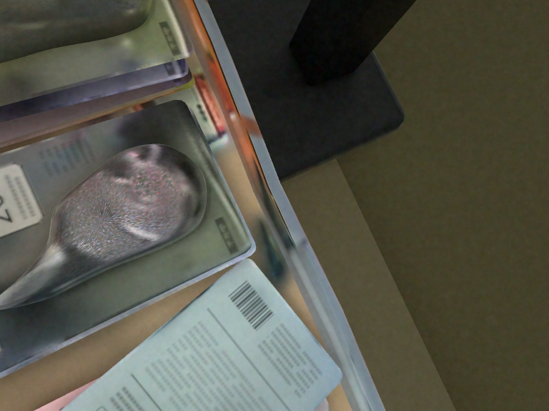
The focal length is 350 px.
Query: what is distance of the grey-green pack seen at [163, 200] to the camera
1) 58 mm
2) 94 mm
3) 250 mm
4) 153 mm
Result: 4
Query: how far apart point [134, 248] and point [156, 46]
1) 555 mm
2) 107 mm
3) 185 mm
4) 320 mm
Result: 2
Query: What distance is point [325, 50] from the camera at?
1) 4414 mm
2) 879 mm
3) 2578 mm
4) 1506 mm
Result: 2
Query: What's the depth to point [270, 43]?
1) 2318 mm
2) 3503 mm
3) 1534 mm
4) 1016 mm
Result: 4
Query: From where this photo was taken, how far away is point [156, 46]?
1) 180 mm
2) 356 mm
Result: 1
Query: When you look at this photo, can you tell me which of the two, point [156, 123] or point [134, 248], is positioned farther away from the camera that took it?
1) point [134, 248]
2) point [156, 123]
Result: 2
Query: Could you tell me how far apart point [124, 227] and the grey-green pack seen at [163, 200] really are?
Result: 20 mm
